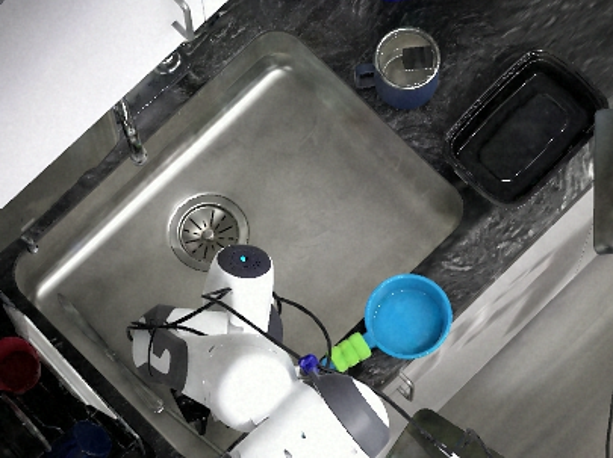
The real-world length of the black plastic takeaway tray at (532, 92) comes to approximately 0.7 feet.
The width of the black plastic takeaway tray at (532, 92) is 0.5 feet.
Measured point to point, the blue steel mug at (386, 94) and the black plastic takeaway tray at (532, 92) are 0.7 feet apart.
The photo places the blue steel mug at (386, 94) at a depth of 12.9 feet.
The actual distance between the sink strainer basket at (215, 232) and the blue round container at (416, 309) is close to 1.2 feet.
